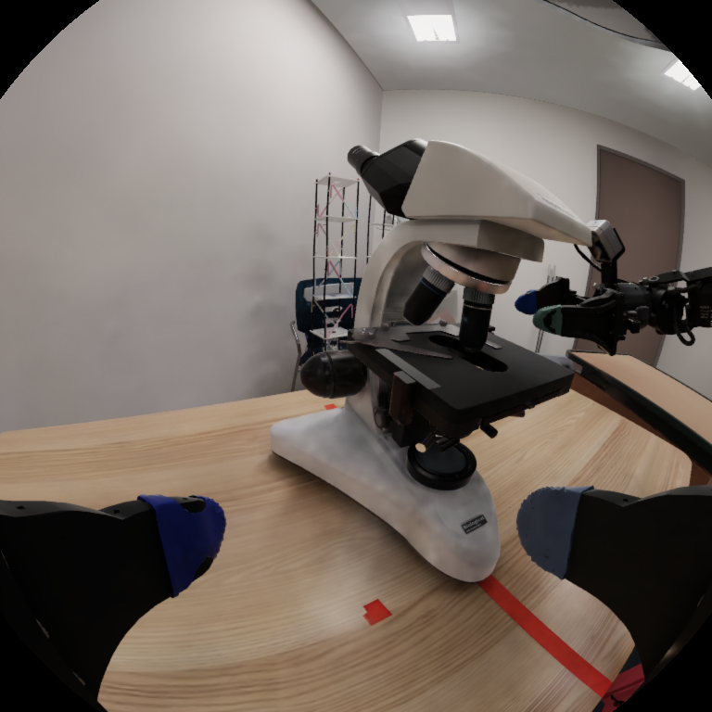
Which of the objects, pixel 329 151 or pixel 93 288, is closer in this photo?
pixel 93 288

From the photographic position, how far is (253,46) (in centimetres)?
72.6

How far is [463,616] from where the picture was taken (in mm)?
176

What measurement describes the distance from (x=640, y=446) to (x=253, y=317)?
139.7 centimetres

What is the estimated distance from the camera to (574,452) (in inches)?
14.98

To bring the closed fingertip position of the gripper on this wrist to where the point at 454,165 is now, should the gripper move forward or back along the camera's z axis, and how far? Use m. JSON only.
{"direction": "forward", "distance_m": 0.060}

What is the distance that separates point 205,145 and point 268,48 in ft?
2.096

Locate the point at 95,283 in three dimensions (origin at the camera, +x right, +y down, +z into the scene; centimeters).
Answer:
(-69.7, -19.5, 58.3)

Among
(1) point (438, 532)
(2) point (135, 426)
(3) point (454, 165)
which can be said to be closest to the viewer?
(3) point (454, 165)

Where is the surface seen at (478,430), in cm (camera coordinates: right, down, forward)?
(19.6, 11.9, 44.6)

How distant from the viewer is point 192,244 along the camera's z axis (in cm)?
87.8

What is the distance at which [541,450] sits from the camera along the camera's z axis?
1.291ft

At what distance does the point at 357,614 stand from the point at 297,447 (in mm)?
194

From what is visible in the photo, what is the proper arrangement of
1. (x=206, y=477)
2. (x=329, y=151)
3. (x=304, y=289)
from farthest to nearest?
(x=329, y=151), (x=304, y=289), (x=206, y=477)

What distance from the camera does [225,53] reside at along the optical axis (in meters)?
0.641

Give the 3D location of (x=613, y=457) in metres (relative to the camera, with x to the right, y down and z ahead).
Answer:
(0.431, 0.170, 0.357)

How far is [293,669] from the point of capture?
0.131 metres

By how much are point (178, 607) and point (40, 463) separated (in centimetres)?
32.7

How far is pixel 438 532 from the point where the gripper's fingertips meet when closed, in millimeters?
160

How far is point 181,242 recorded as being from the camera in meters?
0.832

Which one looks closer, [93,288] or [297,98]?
[93,288]

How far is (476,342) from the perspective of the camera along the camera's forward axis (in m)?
0.206

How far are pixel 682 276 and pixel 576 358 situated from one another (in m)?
0.697

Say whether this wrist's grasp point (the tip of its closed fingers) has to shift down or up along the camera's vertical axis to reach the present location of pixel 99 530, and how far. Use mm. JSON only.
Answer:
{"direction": "up", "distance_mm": 16}

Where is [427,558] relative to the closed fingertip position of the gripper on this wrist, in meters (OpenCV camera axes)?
(0.057, 0.125, 0.130)

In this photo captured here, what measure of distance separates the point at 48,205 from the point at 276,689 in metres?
0.939

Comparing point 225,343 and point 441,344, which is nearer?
point 441,344
